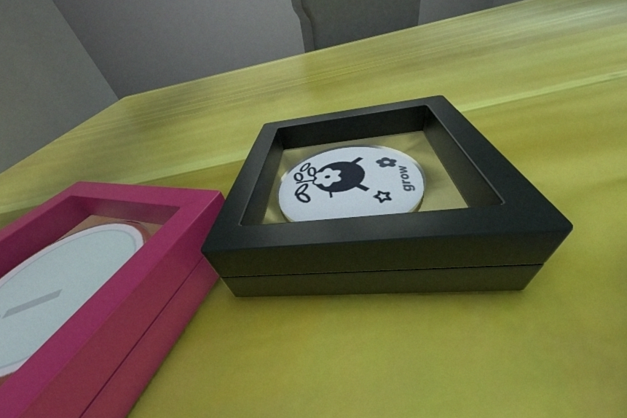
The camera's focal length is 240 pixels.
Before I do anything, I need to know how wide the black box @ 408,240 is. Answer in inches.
2.6 in.
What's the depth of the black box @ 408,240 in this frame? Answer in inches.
1.7 in.
